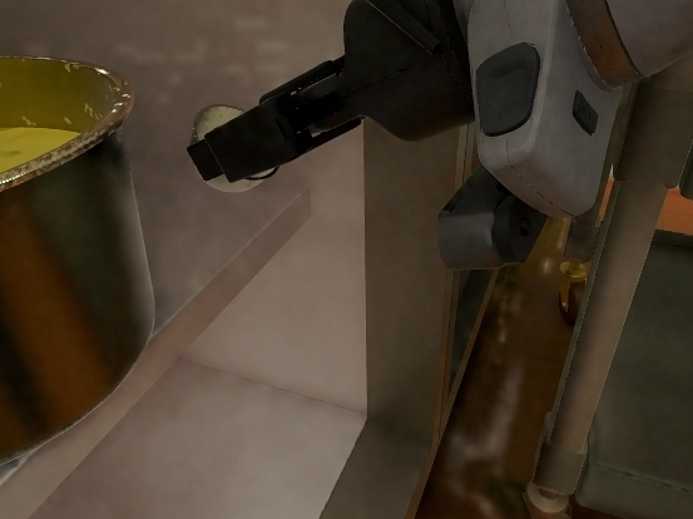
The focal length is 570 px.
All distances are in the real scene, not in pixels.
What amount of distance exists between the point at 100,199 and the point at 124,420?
42.7 cm

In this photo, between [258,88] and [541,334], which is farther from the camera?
[541,334]

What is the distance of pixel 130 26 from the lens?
1.481 feet

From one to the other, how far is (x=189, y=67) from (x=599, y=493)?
554 millimetres

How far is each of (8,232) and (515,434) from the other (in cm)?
75.8

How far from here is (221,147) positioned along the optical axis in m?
0.28

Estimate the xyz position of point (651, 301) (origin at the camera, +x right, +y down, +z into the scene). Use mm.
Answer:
(429, 59, 789)

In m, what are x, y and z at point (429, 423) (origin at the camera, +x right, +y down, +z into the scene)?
(0.080, 0.157, 0.548)

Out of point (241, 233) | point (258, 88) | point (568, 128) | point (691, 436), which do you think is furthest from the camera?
point (691, 436)

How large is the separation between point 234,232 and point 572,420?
36.2 cm

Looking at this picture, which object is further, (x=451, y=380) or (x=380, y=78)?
(x=451, y=380)

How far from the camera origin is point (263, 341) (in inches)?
23.40

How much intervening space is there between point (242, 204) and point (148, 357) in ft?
0.51

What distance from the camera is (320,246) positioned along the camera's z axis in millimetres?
495

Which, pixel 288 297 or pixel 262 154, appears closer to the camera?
pixel 262 154

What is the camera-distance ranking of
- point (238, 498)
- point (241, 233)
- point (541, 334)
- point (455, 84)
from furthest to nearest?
1. point (541, 334)
2. point (238, 498)
3. point (241, 233)
4. point (455, 84)

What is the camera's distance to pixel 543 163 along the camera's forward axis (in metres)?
0.19

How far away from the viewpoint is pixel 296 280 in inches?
20.80

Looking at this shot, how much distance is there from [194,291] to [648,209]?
31.7 centimetres

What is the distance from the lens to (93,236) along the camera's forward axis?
23.3cm

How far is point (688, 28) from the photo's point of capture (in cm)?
18.8

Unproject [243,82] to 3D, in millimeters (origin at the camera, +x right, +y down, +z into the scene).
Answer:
(-78, -135, 438)

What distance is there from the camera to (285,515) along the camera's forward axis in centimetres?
50.2
